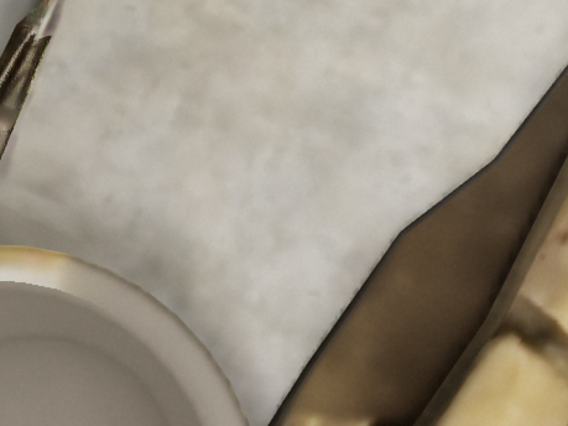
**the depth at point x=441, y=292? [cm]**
Looking through the camera, point x=441, y=292 is about 25.3 cm away.

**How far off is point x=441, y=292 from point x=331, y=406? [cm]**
The actual distance between point x=331, y=406 and point x=441, y=292 is close to 3.1 cm.

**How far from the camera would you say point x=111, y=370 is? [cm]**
The depth of point x=111, y=370 is 24.4 cm.

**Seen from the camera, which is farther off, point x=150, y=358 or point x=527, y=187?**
Given point x=150, y=358 and point x=527, y=187, the farther one from the lens is point x=527, y=187.

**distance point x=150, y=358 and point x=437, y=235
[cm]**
Measured point to point, point x=150, y=358 and point x=437, y=235 are 6.7 cm apart.

